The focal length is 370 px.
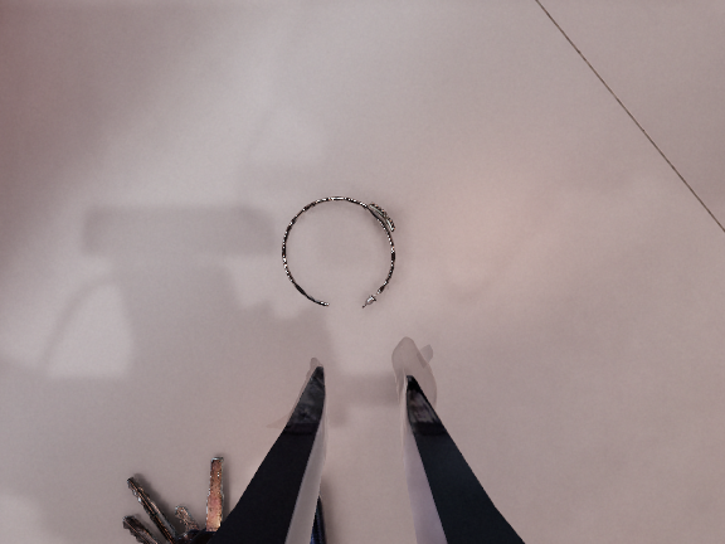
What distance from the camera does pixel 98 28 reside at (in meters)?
0.164

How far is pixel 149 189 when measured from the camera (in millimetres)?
175

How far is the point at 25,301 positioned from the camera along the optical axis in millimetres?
180

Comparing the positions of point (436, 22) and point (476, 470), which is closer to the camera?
point (436, 22)

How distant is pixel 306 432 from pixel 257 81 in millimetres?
153

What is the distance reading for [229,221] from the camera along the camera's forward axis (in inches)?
7.03

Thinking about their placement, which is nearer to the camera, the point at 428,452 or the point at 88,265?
the point at 428,452

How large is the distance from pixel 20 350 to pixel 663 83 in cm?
33.6

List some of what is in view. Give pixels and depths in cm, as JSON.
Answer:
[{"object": "thin metallic hoop", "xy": [300, 213], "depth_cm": 17.6}]

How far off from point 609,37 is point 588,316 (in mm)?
131

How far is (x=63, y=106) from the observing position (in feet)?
0.551

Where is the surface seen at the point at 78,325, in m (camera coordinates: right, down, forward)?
(-0.141, 0.026, 0.183)

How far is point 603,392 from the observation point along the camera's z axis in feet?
0.654

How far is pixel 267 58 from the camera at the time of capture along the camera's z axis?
0.168 metres

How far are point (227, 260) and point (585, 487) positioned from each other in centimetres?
22.7

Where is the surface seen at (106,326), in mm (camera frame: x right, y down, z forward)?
(-127, 27, 184)

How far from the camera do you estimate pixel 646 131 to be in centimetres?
18.0

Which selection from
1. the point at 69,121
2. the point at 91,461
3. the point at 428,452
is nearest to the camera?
the point at 428,452
